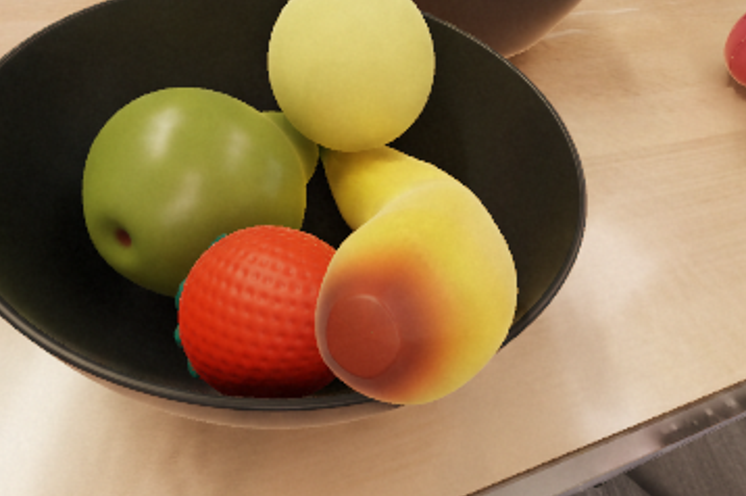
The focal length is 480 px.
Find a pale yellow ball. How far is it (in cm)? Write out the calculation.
Location: (344, 51)
Opposite edges: (268, 62), (433, 62)
Size in the image = 433 − 268 = 165 px
Real size ≈ 5.5 cm
Distance from the camera = focal length × real size / size in the image = 480 × 5.5 / 165 = 16.0 cm
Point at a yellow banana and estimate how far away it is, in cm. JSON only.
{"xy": [446, 286], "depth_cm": 5.3}
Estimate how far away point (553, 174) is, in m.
0.15
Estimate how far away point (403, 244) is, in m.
0.06
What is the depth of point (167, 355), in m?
0.15
